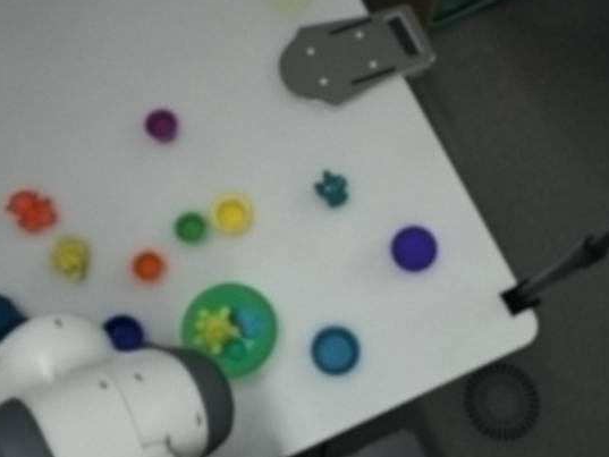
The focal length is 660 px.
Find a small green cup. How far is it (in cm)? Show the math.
Pixel: (185, 223)
Edges: (189, 210), (189, 244)
Span in pixels = 244 − 210 = 34 px
Actual span ≈ 6.1 cm
Distance = focal length × actual span / span in pixels = 660 × 6.1 / 34 = 118.4 cm
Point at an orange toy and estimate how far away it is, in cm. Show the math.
Pixel: (32, 216)
Edges: (17, 191), (47, 226)
Span in pixels = √((47 − 17)² + (226 − 191)²) = 46 px
Actual span ≈ 7.7 cm
Distance = focal length × actual span / span in pixels = 660 × 7.7 / 46 = 110.5 cm
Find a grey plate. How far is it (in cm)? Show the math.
Pixel: (319, 65)
Edges: (283, 86), (418, 20)
Span in pixels = √((418 − 283)² + (86 − 20)²) = 150 px
Actual span ≈ 29.4 cm
Distance = focal length × actual span / span in pixels = 660 × 29.4 / 150 = 129.4 cm
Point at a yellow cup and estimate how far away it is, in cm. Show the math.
Pixel: (234, 218)
Edges: (214, 205), (247, 221)
Span in pixels = √((247 − 214)² + (221 − 205)²) = 37 px
Actual span ≈ 6.5 cm
Distance = focal length × actual span / span in pixels = 660 × 6.5 / 37 = 115.9 cm
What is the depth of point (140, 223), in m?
1.181
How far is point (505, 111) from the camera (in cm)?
196.1
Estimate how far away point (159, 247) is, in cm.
116.8
